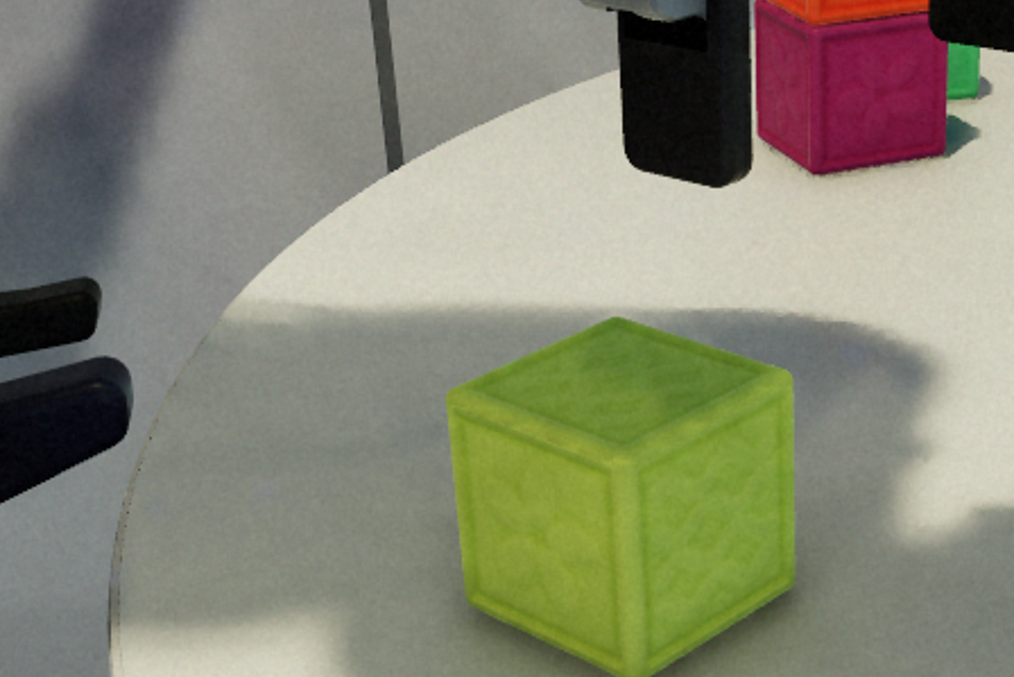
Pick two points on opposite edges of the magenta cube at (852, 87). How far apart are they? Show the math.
Actual size ≈ 7.3 cm
Endpoints: (756, 87), (947, 87)
Size in the image = 947 - 756 = 191 px
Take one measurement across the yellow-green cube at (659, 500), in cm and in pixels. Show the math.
Actual size ≈ 7.4 cm
Endpoints: (454, 500), (793, 500)
Size in the image = 793 - 454 = 339 px
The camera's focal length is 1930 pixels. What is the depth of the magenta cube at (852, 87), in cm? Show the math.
Distance = focal length × actual size / size in the image = 1930 × 7.3 / 191 = 73.8 cm
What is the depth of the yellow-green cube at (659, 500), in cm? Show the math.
Distance = focal length × actual size / size in the image = 1930 × 7.4 / 339 = 42.1 cm
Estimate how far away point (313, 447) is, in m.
0.514
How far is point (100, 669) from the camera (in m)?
1.602
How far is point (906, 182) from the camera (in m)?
0.685
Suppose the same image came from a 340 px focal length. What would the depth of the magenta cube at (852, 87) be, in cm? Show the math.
Distance = focal length × actual size / size in the image = 340 × 7.3 / 191 = 13.0 cm
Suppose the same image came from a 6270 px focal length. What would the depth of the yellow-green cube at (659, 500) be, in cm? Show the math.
Distance = focal length × actual size / size in the image = 6270 × 7.4 / 339 = 136.9 cm
